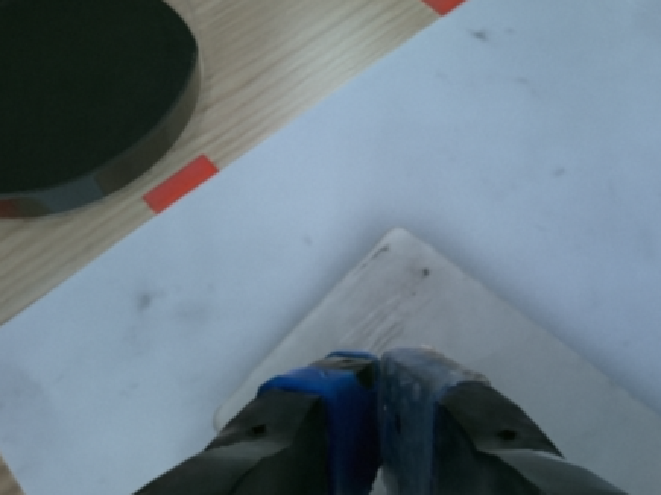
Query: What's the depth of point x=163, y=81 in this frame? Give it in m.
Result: From the lens, point x=163, y=81 is about 0.197 metres away.
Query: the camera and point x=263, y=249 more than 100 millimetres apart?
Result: yes
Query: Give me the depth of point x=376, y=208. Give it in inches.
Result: The distance between the lens and point x=376, y=208 is 7.0 inches.
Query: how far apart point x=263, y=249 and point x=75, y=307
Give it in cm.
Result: Point x=75, y=307 lies at a distance from point x=263, y=249 of about 4.6 centimetres.
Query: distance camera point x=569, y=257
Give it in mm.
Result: Looking through the camera, point x=569, y=257 is about 169 millimetres away.
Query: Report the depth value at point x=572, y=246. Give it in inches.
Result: Looking through the camera, point x=572, y=246 is about 6.7 inches away.
